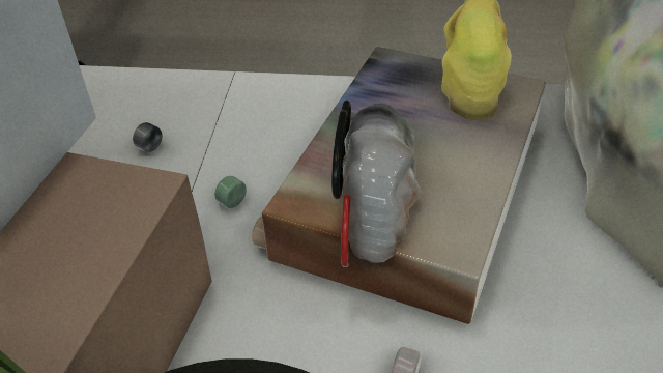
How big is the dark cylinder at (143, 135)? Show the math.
True size ≈ 2.2 cm
Opposite edges: (134, 131), (160, 143)
Size in the image = √((160 - 134)² + (143 - 131)²) = 29 px
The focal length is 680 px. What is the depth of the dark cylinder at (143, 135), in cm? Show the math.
Depth = focal length · true size / size in the image = 680 · 2.2 / 29 = 51.6 cm
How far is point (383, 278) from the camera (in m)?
0.395
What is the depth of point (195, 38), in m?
2.051
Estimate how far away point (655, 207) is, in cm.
38.8
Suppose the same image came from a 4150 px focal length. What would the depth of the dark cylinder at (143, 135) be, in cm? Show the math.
Depth = focal length · true size / size in the image = 4150 · 2.2 / 29 = 314.8 cm
